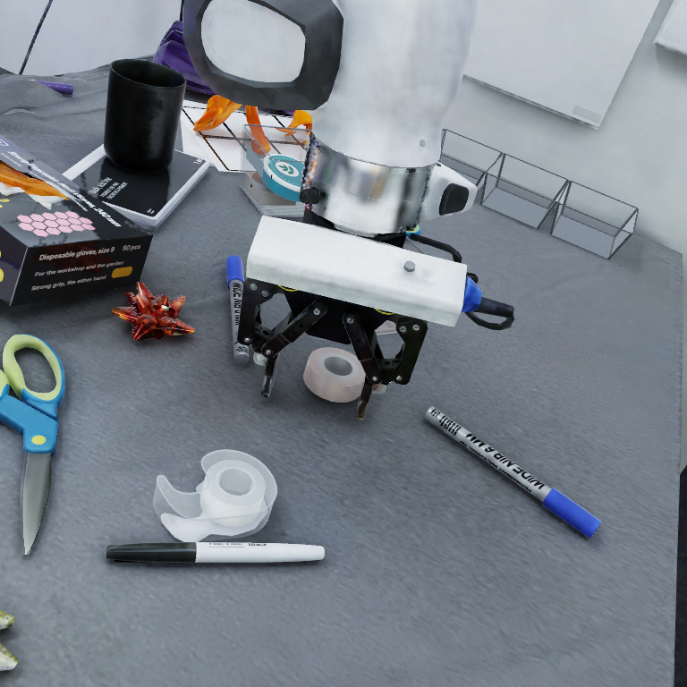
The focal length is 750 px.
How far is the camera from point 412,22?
42.0 cm

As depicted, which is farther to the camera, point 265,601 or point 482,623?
point 482,623

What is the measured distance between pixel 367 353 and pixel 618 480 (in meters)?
0.270

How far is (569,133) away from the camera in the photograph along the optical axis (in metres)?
1.183

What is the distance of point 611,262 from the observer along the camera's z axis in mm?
1078

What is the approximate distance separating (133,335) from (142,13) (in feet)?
3.250

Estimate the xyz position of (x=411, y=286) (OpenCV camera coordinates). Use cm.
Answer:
(4.0, -3.4, 44.7)

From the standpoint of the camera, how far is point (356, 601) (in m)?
0.483

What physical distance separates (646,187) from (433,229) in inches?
15.91

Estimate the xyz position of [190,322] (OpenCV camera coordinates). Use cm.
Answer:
(-13.9, -1.9, 67.9)

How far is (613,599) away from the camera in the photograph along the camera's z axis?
1.789 feet

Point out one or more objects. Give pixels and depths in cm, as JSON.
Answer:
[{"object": "marker", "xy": [509, 467], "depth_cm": 61.6}, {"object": "clear tape", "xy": [246, 490], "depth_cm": 50.0}, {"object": "black mug", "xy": [141, 106], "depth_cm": 80.5}, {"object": "clear compartment organizer", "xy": [609, 230], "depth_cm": 105.0}]

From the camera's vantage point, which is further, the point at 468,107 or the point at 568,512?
the point at 468,107

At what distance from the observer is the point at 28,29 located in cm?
150.2

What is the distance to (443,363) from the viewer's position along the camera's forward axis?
2.425 feet

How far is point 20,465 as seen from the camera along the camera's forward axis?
497 millimetres

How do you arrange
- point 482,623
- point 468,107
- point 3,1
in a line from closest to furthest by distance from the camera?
point 482,623
point 468,107
point 3,1

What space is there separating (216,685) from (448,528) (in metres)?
0.214
